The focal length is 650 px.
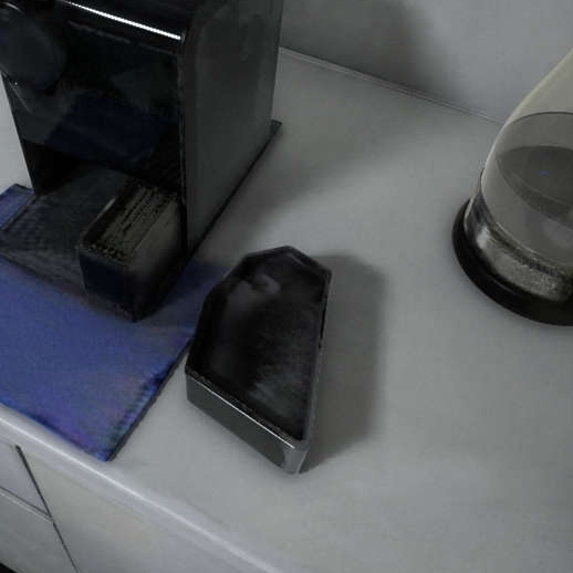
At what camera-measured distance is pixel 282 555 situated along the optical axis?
45.9 cm

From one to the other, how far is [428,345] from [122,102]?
1.075ft

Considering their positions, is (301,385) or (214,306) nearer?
(301,385)

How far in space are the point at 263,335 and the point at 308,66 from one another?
0.438 meters

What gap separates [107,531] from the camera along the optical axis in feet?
1.975

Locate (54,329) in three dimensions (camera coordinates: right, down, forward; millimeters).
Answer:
(-195, 36, 536)

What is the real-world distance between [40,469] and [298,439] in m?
0.239

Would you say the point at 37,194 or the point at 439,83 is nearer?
the point at 37,194

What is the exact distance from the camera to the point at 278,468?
495 millimetres

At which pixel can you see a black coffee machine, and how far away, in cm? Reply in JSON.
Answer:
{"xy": [127, 63], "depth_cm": 44.7}

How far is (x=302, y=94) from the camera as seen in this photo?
77.8 cm

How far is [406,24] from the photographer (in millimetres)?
740

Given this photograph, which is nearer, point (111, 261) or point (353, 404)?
point (111, 261)

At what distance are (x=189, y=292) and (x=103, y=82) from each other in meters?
0.197

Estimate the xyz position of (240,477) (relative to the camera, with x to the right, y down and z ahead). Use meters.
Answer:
(-0.034, 0.139, 0.488)

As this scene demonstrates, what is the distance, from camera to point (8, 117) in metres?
0.696

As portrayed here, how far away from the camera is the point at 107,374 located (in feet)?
1.697

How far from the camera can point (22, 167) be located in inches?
25.67
